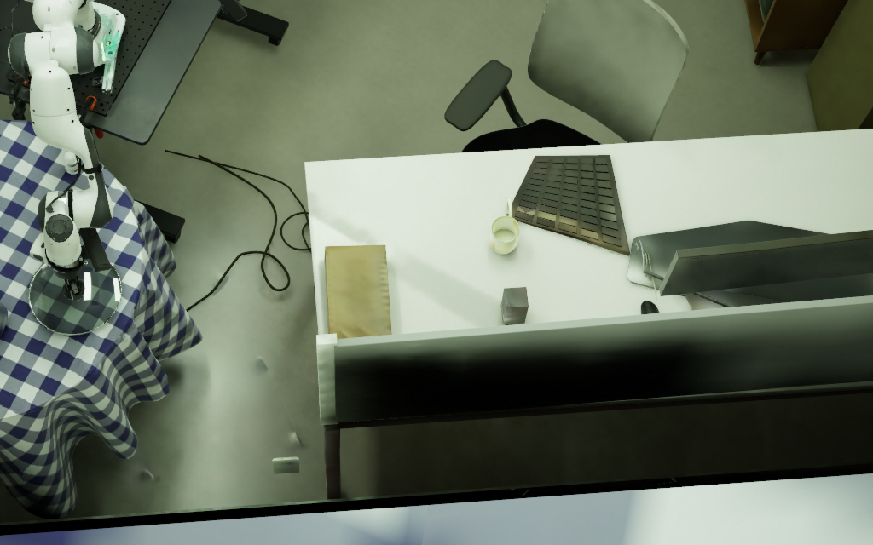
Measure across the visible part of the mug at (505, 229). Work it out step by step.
Actual size ≈ 15.2 cm
Opposite edges: (502, 253), (509, 199)
Size in the image = √((509 − 502)² + (253 − 199)²) = 54 px
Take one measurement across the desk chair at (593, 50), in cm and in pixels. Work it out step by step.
Actual size ≈ 44.0 cm
Opposite edges: (537, 26), (675, 86)
Size in the image = √((675 − 537)² + (86 − 26)²) = 150 px
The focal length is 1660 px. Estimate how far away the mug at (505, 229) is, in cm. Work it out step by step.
Distance from the camera = focal length × actual size / size in the image = 1660 × 15.2 / 54 = 467.3 cm
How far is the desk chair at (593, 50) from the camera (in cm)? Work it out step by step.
Distance from the camera = focal length × actual size / size in the image = 1660 × 44.0 / 150 = 486.9 cm
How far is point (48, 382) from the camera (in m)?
4.36
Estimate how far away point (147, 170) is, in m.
5.47
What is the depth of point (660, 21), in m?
4.53
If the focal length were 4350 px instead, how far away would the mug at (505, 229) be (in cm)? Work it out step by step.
Distance from the camera = focal length × actual size / size in the image = 4350 × 15.2 / 54 = 1224.4 cm
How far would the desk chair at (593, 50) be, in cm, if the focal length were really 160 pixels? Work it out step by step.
Distance from the camera = focal length × actual size / size in the image = 160 × 44.0 / 150 = 46.9 cm
